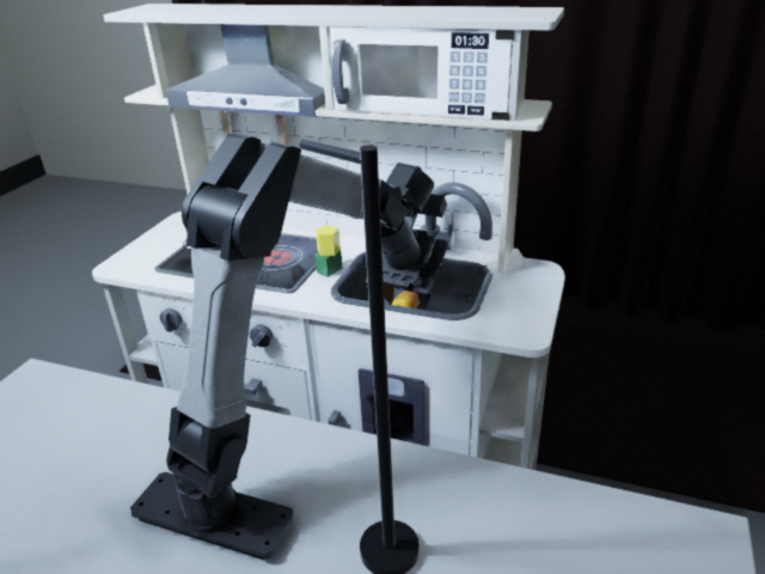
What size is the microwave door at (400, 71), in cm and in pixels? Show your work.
Actual size: about 25.5 cm
Endpoints: (332, 70), (510, 74)
Size in the image = sqrt((510 - 332)^2 + (74 - 70)^2) = 178 px
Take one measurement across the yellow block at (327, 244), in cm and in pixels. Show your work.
Actual size: about 5.2 cm
Endpoints: (326, 225), (329, 255)
Size in the image = sqrt((329 - 326)^2 + (255 - 225)^2) = 30 px
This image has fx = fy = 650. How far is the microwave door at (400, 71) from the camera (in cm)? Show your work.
Depth = focal length * actual size / size in the image = 650 * 25.5 / 178 = 93.1 cm
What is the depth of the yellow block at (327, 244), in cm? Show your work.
Depth = focal length * actual size / size in the image = 650 * 5.2 / 30 = 112.7 cm
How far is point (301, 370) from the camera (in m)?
1.093
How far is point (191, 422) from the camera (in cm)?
74.6
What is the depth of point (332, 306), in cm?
101.8
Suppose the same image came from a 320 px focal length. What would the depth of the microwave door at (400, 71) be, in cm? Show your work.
Depth = focal length * actual size / size in the image = 320 * 25.5 / 178 = 45.8 cm
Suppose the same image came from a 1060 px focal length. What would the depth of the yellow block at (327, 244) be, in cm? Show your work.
Depth = focal length * actual size / size in the image = 1060 * 5.2 / 30 = 183.7 cm
